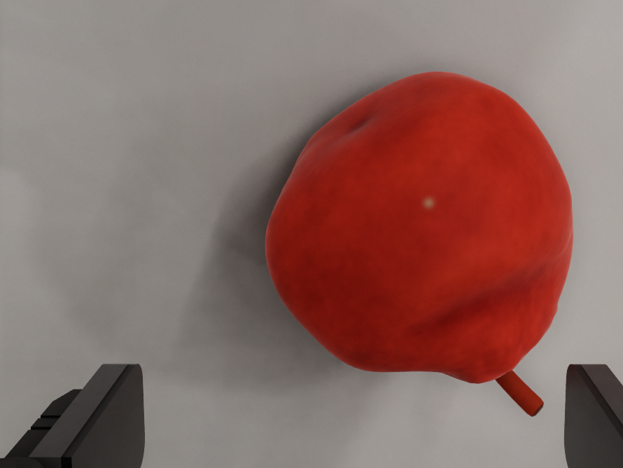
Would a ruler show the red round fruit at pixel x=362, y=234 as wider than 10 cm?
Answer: No.
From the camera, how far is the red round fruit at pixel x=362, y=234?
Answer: Approximately 0.167 m.
